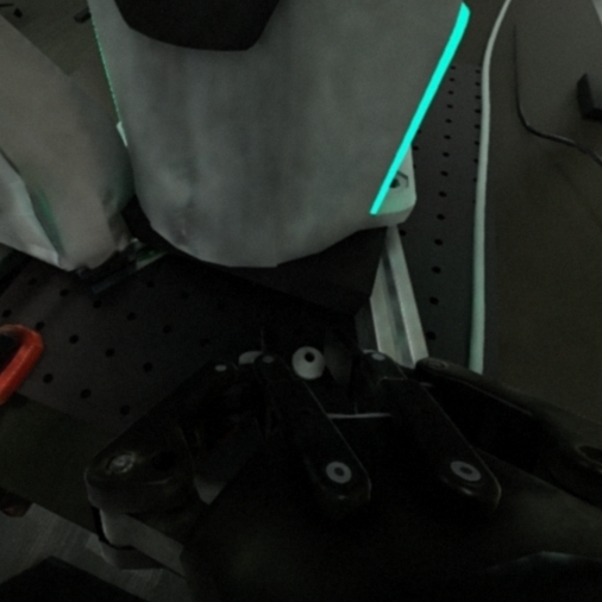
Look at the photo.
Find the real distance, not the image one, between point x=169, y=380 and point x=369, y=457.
Approx. 12.0 cm.
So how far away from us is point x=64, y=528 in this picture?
Approx. 70.3 cm.
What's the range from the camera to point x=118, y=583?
Approx. 68.9 cm.
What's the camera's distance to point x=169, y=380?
Approx. 15.0 cm.
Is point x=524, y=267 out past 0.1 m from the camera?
Yes.
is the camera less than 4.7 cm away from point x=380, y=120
No.
